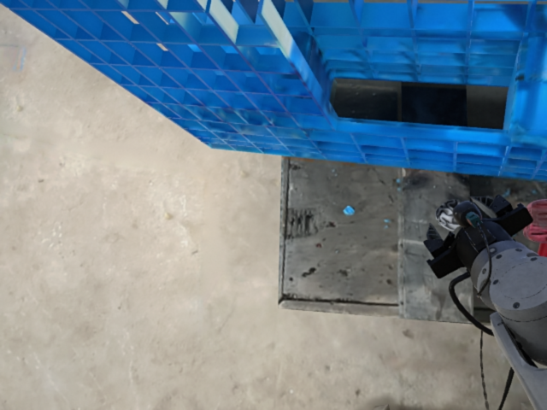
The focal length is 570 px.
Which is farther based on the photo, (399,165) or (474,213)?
(399,165)

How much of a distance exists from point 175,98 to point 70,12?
21.4cm

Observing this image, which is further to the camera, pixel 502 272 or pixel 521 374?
pixel 502 272

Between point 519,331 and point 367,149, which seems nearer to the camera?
point 519,331

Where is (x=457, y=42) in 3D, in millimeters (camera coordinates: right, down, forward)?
(237, -209, 727)

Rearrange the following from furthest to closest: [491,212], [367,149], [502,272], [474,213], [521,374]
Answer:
[367,149]
[491,212]
[474,213]
[502,272]
[521,374]

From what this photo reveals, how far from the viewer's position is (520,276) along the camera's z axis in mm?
580

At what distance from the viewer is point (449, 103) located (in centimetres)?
86.7

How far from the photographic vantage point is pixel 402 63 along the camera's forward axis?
32.10 inches

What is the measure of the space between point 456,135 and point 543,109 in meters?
0.098

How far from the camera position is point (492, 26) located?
65.6cm

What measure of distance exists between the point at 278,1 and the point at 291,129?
0.179m

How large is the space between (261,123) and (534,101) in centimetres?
33.8

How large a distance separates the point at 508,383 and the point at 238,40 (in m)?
0.601

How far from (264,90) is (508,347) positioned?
0.376 meters

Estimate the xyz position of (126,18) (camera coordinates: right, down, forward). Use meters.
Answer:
(-0.142, -0.180, 0.546)

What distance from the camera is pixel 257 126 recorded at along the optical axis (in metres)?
0.829

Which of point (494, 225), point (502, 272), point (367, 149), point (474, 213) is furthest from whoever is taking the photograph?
point (367, 149)

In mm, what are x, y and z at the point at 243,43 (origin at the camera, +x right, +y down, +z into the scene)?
(-28, -148, 517)

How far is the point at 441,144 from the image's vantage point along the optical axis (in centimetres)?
74.5

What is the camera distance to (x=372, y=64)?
81.1 cm

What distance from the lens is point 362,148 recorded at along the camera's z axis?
2.695ft

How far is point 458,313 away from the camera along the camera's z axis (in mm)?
808
